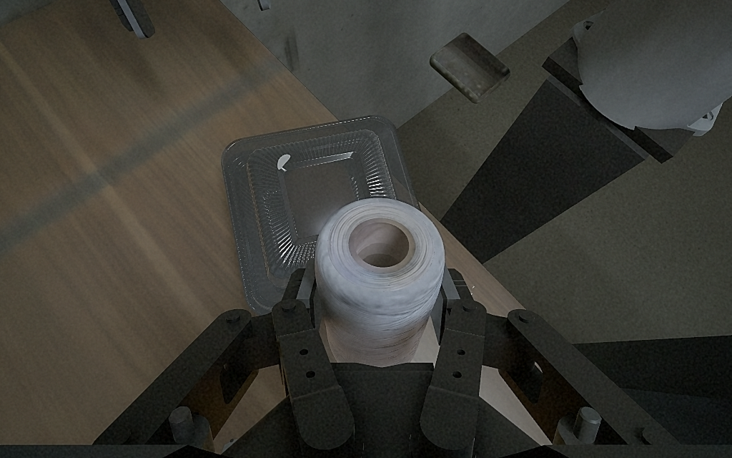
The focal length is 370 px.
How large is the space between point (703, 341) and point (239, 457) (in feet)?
2.94

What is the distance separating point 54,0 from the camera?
0.42 meters

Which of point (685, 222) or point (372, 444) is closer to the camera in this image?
point (372, 444)

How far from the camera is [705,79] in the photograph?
346 mm

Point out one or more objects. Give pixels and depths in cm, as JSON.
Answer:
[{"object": "white string roll", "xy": [361, 300], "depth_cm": 12.2}]

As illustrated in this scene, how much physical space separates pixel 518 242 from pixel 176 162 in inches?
46.62

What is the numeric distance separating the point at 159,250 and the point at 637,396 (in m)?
0.88

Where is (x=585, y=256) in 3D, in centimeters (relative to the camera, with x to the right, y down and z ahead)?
(76.4, 9.6, 130.0)

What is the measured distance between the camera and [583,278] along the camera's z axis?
1.27m

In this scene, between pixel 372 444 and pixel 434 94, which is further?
pixel 434 94

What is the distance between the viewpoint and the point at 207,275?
0.33 m

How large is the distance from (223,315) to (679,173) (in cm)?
183.4

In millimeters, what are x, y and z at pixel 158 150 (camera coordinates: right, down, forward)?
(-205, -77, 368)

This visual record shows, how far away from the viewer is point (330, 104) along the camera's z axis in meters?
0.97

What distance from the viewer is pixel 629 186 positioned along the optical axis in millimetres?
1405

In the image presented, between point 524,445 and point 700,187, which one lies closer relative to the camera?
point 524,445

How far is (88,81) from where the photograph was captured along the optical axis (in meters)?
0.39

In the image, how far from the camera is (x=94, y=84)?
387 mm
